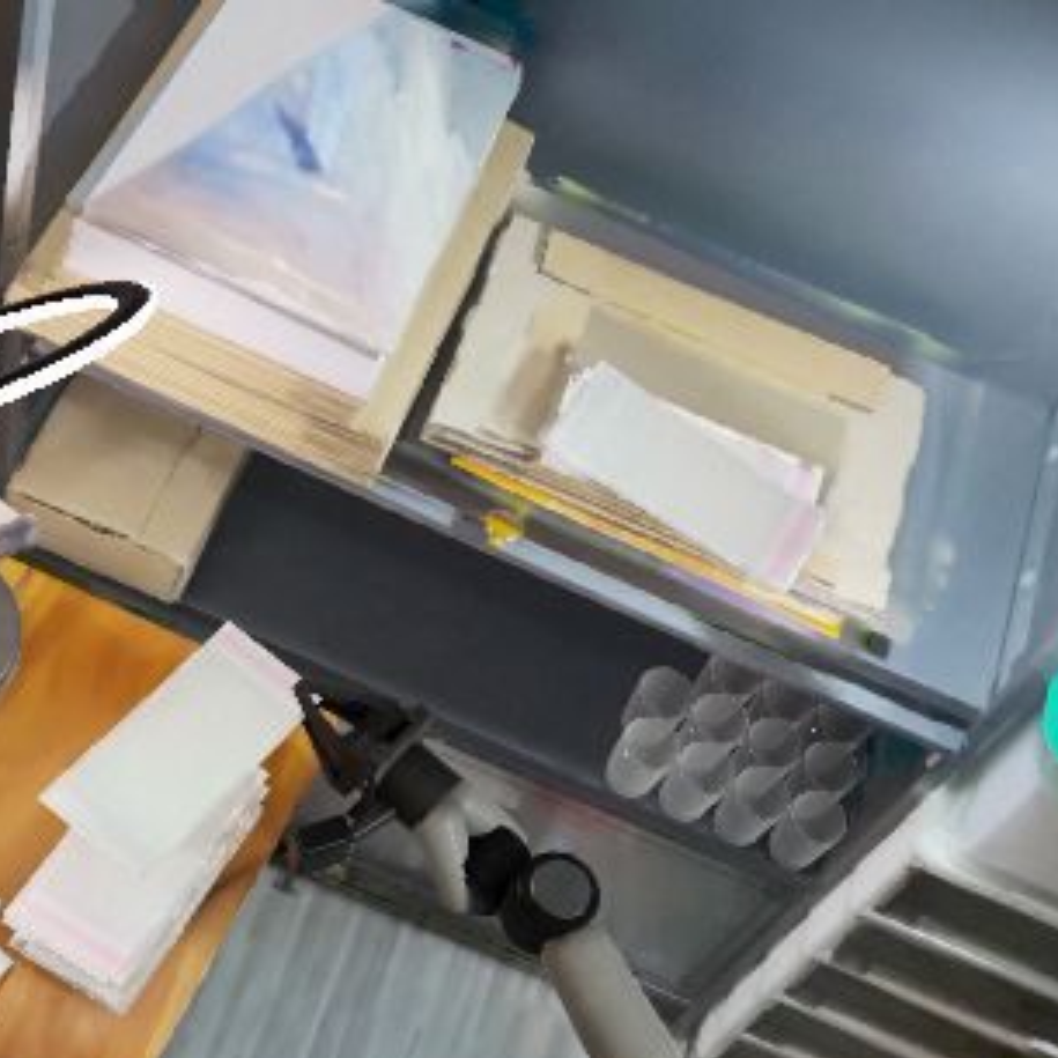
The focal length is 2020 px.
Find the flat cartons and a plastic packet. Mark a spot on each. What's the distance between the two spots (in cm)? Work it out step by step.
Flat cartons: at (320, 435), depth ≈ 141.9 cm
Plastic packet: at (192, 709), depth ≈ 150.9 cm
Gap across the image ≈ 22.3 cm
Depth gap = 150.9 − 141.9 = 9.0 cm
Total distance = √(gap across the image² + depth gap²) = √(22.3² + 9.0²) = 24.0 cm
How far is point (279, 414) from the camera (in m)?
1.415
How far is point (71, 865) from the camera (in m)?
1.511
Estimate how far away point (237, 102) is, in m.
1.388
